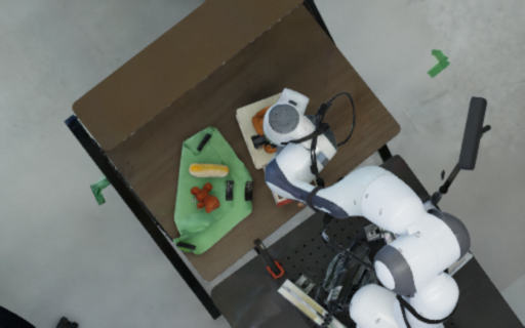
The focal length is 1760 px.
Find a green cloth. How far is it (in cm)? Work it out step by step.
Position in the image: (235, 187)
Edge pixels: (209, 247), (220, 134)
Apparent size = sqrt((220 - 209)^2 + (247 - 134)^2) = 114 px
Real size: about 28.7 cm
Depth = focal length * real size / apparent size = 1760 * 28.7 / 114 = 443.1 cm
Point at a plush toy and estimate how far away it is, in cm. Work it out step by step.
Position in the image: (209, 202)
Edge pixels: (200, 188), (210, 212)
Apparent size = sqrt((210 - 200)^2 + (212 - 188)^2) = 26 px
Real size: about 6.6 cm
Depth = focal length * real size / apparent size = 1760 * 6.6 / 26 = 446.8 cm
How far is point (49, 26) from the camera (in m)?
5.17
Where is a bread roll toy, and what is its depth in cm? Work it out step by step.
Position in the image: (207, 170)
Edge pixels: (188, 170), (228, 170)
Apparent size = 228 - 188 = 40 px
Real size: about 10.0 cm
Depth = focal length * real size / apparent size = 1760 * 10.0 / 40 = 440.0 cm
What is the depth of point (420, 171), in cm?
517.1
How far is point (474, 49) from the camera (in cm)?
521.1
